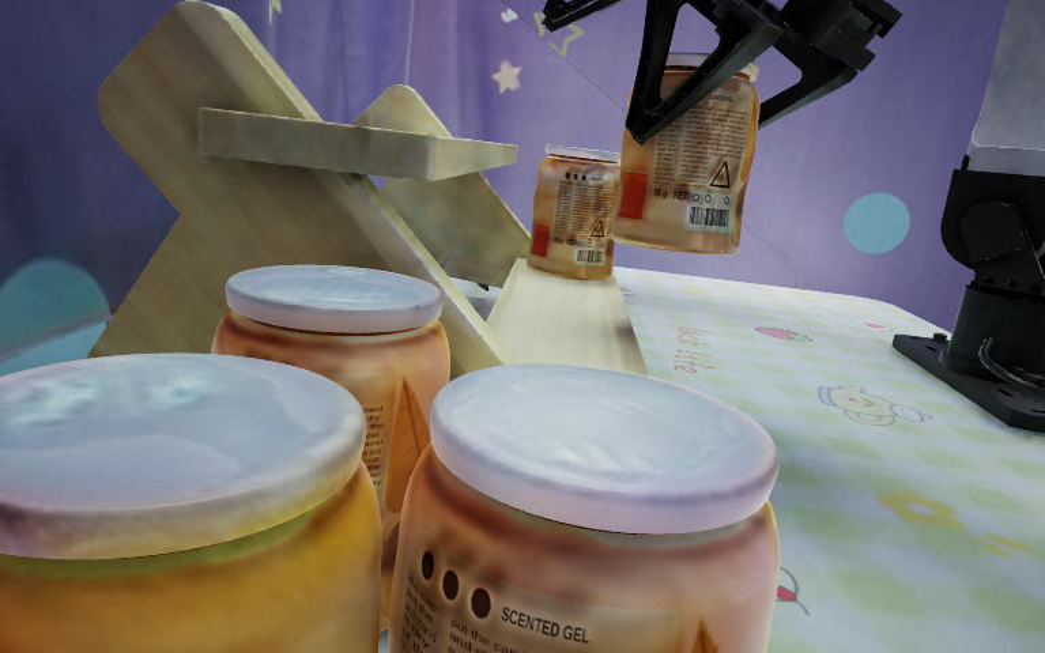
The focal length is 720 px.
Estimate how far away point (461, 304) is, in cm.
27.0
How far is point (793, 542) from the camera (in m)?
0.27
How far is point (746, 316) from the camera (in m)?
0.68
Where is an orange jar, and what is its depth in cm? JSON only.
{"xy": [668, 197], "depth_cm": 33.4}
